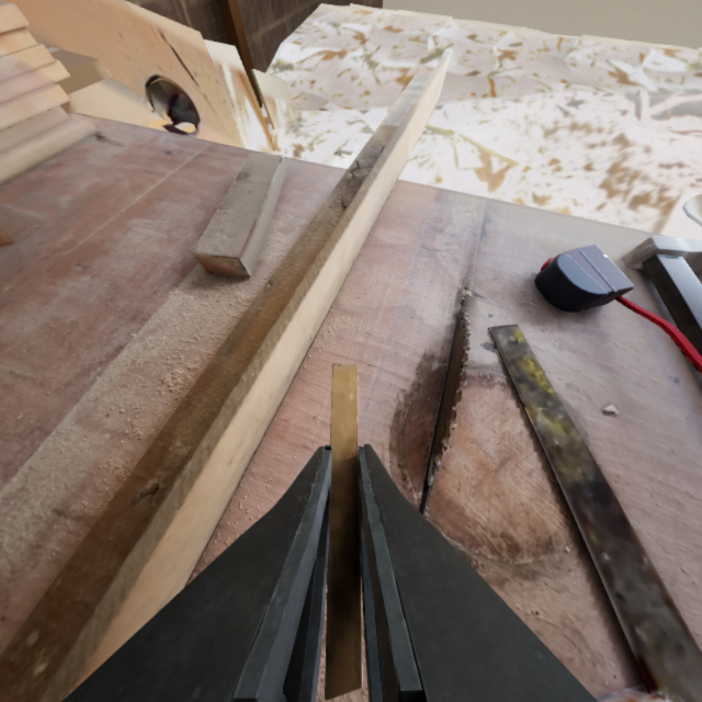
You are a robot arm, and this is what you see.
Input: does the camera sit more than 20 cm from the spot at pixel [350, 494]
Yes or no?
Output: no
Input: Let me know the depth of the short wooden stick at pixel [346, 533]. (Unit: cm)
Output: 7.6 cm
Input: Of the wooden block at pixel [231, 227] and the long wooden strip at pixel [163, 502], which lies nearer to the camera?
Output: the long wooden strip
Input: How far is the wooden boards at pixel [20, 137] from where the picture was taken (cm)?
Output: 36.5 cm
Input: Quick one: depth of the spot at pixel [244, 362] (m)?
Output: 0.198 m
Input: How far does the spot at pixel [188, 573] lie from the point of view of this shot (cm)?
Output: 15.6 cm
